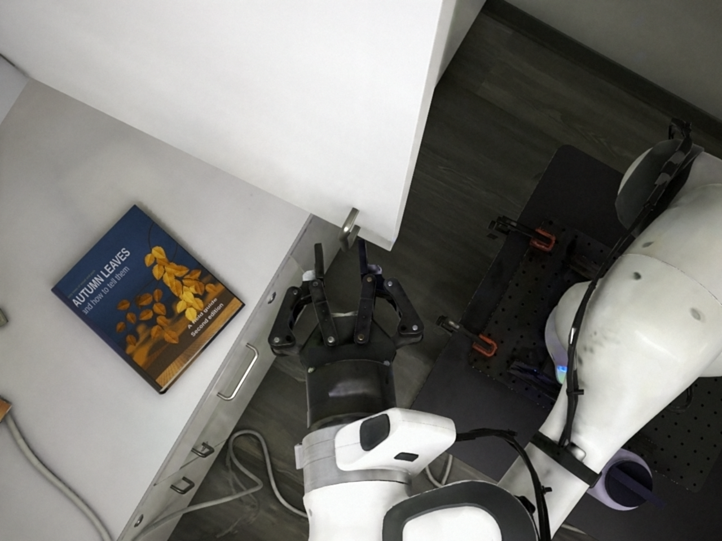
Relative to the camera, the thick book at (131, 293) sits at a depth of 1.33 m.
Comparing the point at (349, 104) with the power cord at (295, 510), the nearer to the camera is the point at (349, 104).
Between the point at (413, 187) and the point at (40, 410), the one that lies farther from the camera is the point at (413, 187).
A string stretched from the point at (571, 28) to the power cord at (295, 510) would measure 1.44 m.
